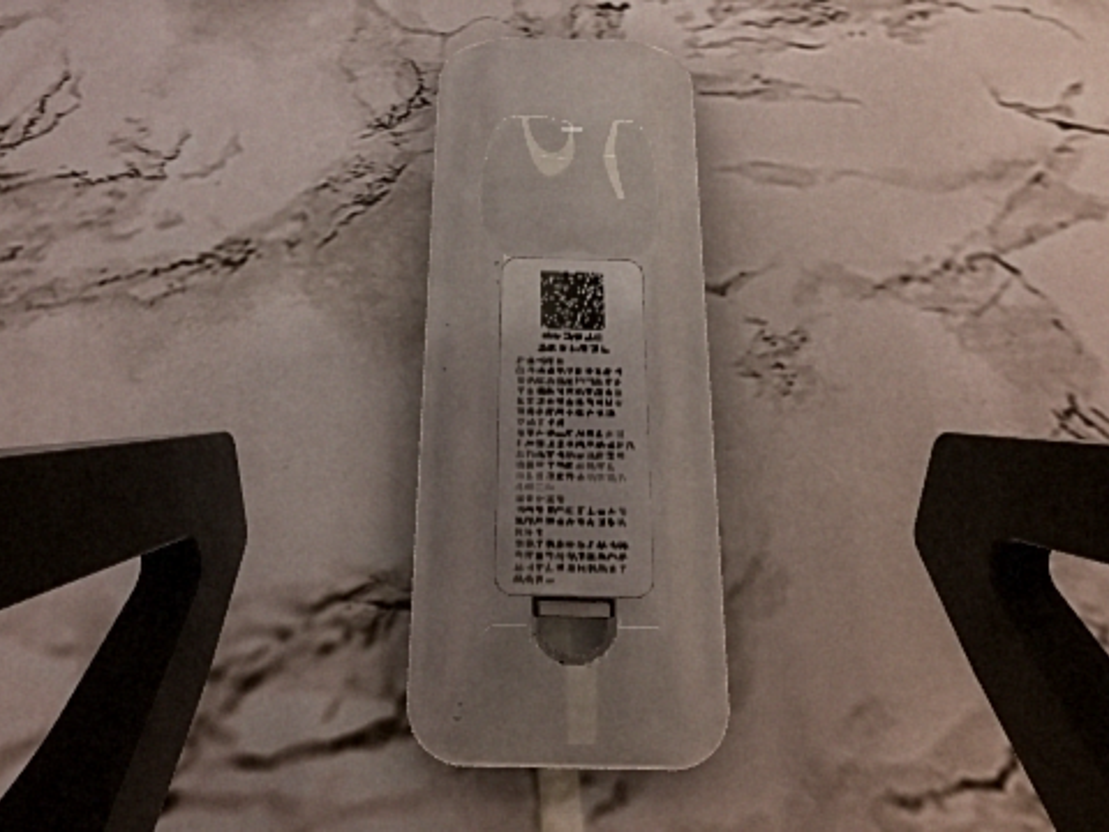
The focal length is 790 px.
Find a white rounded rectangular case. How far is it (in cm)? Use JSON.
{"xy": [520, 174], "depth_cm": 14.5}
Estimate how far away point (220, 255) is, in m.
0.162
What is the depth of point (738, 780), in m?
0.134
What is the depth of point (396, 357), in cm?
15.6
